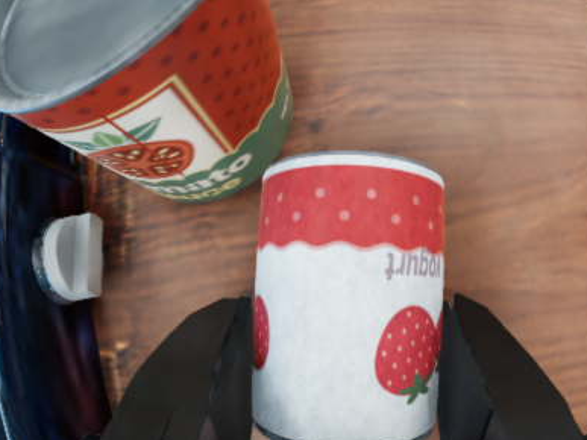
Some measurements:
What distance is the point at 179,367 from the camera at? 0.067 m
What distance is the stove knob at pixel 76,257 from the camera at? 0.115 m
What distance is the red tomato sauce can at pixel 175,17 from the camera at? 0.054 m
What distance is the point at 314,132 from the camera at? 0.135 m
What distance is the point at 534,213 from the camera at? 0.121 m
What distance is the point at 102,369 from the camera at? 0.130 m
